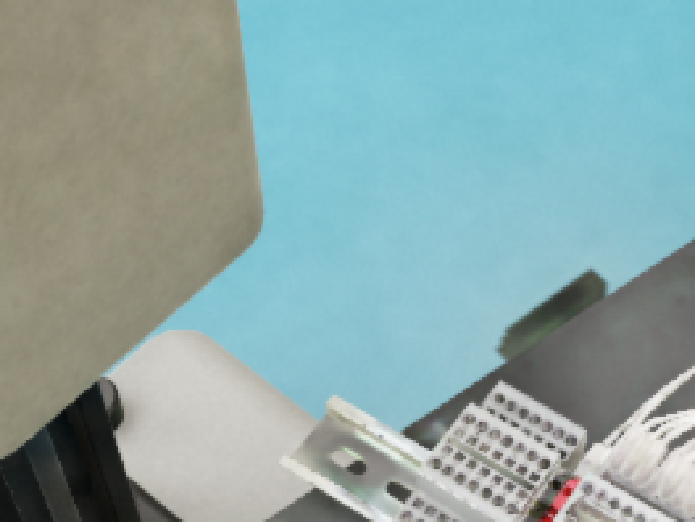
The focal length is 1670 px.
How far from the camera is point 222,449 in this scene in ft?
4.036

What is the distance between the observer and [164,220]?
63.7 centimetres

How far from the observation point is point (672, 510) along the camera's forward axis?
0.566 meters

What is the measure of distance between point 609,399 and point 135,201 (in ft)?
0.634

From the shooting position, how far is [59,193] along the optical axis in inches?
22.74

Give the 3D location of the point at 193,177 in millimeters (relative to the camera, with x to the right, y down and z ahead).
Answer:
(-57, -31, 636)

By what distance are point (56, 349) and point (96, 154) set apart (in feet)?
0.285

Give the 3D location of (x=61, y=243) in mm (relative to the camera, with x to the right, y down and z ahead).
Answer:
(-99, -6, 595)

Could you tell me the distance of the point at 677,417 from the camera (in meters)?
0.566

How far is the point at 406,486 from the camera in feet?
2.027

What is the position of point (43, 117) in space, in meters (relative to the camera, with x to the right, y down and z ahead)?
(-0.097, -0.046, 0.549)

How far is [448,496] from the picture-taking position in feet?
1.851

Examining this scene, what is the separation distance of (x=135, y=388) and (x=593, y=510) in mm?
748

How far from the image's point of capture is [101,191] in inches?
23.44

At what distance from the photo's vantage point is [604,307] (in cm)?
66.4
